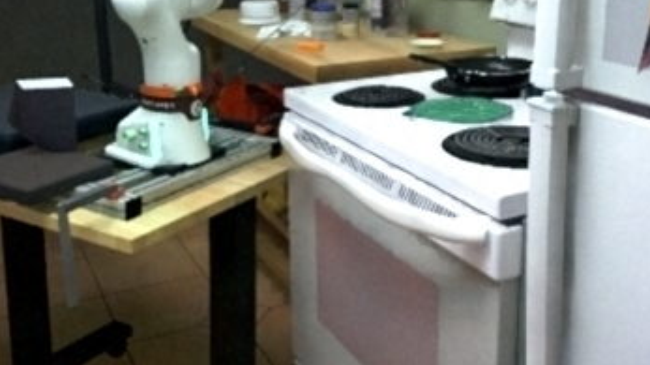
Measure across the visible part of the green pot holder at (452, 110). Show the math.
Real size ≈ 19.6 cm
Edges: (408, 110), (513, 110)
Apparent size = 513 - 408 = 105 px
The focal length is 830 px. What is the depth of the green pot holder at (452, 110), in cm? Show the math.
Depth = focal length × real size / apparent size = 830 × 19.6 / 105 = 154.9 cm
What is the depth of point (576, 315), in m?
0.828
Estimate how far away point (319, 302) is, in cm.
173.3
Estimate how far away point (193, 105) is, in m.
1.648
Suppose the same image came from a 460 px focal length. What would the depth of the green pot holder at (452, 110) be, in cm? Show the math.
Depth = focal length × real size / apparent size = 460 × 19.6 / 105 = 85.9 cm
